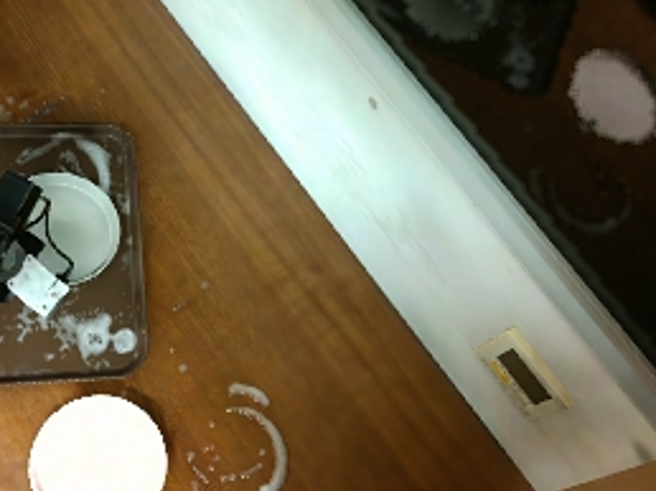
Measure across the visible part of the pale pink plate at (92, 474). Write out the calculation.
Actual span ≈ 18.4 cm
Opposite edges: (31, 465), (164, 465)
Span in pixels = 164 - 31 = 133 px
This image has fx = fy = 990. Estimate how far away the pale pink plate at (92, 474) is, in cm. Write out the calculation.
Distance from the camera = focal length · actual span / span in pixels = 990 · 18.4 / 133 = 137.0 cm
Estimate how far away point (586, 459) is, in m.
1.335
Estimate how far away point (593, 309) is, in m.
1.205
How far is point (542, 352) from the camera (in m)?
1.290
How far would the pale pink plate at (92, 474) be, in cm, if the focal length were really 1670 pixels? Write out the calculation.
Distance from the camera = focal length · actual span / span in pixels = 1670 · 18.4 / 133 = 231.0 cm
